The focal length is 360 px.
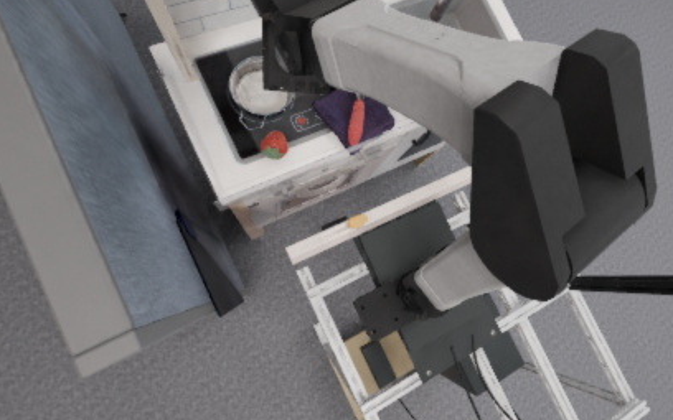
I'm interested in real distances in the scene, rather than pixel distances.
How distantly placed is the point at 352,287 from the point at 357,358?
0.227 meters

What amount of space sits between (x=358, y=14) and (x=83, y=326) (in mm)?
311

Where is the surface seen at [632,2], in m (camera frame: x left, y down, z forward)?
(-1.404, -0.984, 1.640)

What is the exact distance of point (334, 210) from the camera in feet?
4.116

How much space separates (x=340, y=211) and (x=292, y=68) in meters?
0.918

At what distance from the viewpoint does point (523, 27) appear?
1517 millimetres

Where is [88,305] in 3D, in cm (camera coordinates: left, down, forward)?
(18.3, 7.1, 28.1)

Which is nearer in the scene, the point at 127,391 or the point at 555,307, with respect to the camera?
the point at 127,391

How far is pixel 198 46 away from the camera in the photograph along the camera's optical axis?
24.18 inches

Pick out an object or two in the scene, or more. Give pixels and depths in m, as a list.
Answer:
- toy oven door (301, 191): 0.746 m
- silver metal pot (251, 93): 0.607 m
- purple towel (335, 102): 0.615 m

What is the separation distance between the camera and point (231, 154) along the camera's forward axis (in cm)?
59.0

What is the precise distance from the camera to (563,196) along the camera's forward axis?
0.170 m

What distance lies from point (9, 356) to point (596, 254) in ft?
4.592

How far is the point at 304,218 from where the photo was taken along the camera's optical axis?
1235mm

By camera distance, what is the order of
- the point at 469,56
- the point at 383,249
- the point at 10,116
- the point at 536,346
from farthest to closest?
the point at 536,346
the point at 383,249
the point at 10,116
the point at 469,56

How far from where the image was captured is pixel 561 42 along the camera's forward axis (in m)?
1.534

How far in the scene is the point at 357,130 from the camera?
1.969 feet

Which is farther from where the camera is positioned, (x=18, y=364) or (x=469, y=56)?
(x=18, y=364)
